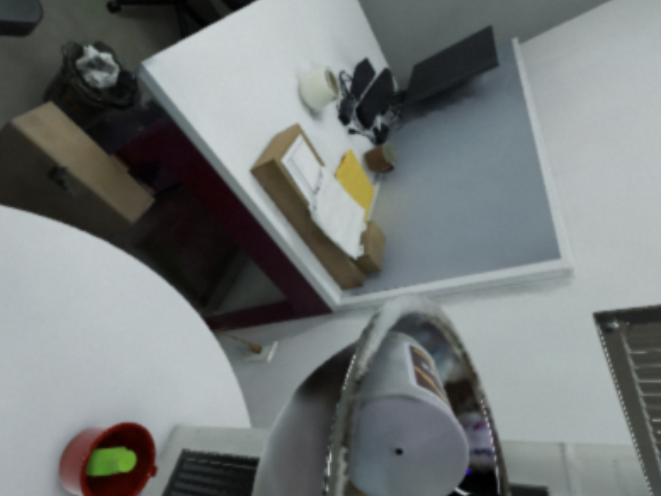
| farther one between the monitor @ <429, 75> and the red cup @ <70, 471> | The monitor. |
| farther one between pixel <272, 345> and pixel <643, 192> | Pixel <272, 345>. |
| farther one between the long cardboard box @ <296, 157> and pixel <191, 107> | The long cardboard box @ <296, 157>. |
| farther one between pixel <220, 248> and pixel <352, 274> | Pixel <220, 248>. |
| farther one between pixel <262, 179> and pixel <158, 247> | Pixel <158, 247>. |
